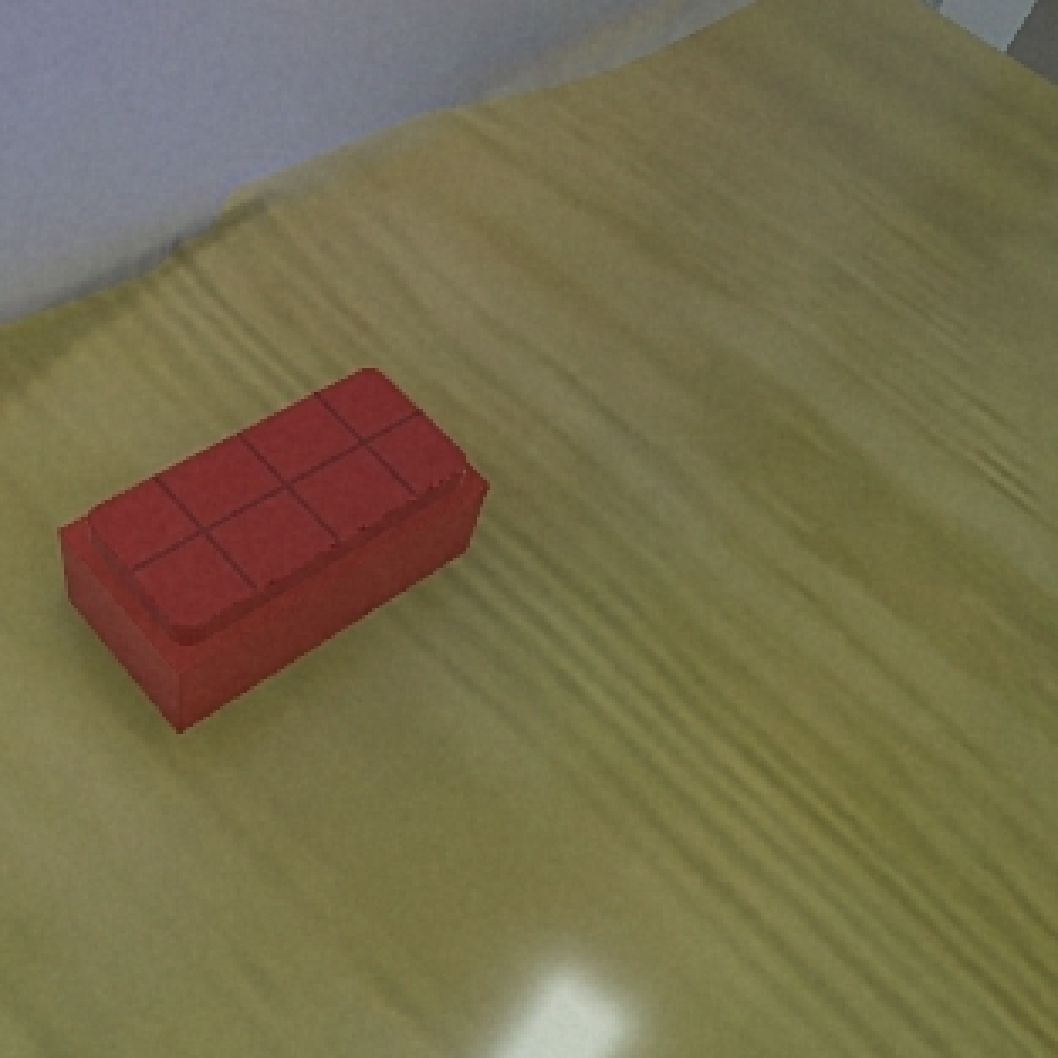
**What gripper opening do I need for the long red brick?
1. 3.8 centimeters 2. 2.2 centimeters**
1.

**How long do you think the long red brick is?
1. 6.5 centimeters 2. 13.5 centimeters**
1.

**camera to the long red brick distance pls
1. 3.9 centimeters 2. 8.4 centimeters 3. 18.5 centimeters**
3.

